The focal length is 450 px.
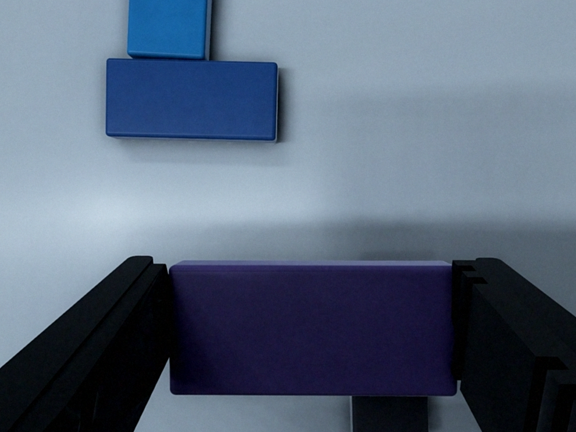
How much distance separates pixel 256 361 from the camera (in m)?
0.066

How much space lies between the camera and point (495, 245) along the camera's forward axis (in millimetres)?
119

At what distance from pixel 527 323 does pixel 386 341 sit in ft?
0.073

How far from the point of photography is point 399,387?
66 millimetres

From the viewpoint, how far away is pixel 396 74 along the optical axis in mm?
118

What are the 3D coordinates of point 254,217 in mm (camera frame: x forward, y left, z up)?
(120, 9, 0)

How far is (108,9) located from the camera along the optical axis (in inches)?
4.68

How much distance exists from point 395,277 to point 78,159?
0.308 ft

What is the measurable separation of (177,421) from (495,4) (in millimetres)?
141

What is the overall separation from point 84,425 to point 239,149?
0.087 m

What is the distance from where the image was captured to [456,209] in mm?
119

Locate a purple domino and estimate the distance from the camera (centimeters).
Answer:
[234,343], 6.6 centimeters

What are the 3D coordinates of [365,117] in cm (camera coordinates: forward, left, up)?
(11.9, -2.1, 2.6)

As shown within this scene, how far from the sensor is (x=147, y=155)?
12.0cm

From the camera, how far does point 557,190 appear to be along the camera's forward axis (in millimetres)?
119

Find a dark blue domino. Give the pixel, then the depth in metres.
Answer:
(161, 100), 0.112 metres
